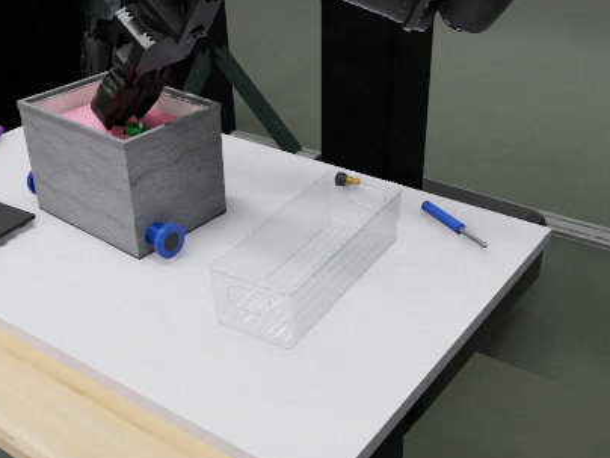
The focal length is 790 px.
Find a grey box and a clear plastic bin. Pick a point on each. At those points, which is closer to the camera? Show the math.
Grey box: pixel (83, 162), depth ≈ 91.2 cm
Clear plastic bin: pixel (271, 301), depth ≈ 74.6 cm
Compare the depths: 74.6 < 91.2
Closer: clear plastic bin
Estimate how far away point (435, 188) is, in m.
1.725
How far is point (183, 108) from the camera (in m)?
0.972
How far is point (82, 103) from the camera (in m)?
1.019
